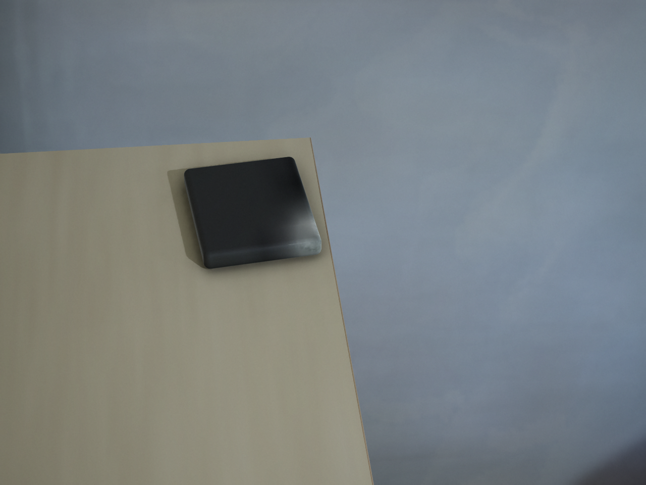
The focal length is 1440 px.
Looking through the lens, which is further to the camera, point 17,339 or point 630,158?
point 630,158

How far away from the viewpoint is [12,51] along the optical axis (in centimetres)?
147.5

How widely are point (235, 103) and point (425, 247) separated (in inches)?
12.55

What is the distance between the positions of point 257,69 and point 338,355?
608 mm

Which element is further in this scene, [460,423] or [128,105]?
[460,423]

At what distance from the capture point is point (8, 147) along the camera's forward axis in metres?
1.552

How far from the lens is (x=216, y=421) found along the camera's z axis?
0.938m

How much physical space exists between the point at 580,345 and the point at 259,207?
90.3 cm

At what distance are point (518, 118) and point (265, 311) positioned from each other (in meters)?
0.682

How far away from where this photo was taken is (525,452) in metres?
2.007

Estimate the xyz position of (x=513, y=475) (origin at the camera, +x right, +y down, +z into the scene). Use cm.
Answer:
(27.0, 33.1, 203.7)

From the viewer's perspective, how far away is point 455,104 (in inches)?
62.67

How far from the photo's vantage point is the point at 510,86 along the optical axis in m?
1.586

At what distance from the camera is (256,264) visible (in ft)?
3.449

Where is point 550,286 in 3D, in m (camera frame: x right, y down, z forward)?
(0.285, 0.055, 1.798)

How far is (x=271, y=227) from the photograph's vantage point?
3.475 ft

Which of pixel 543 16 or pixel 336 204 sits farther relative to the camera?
pixel 336 204
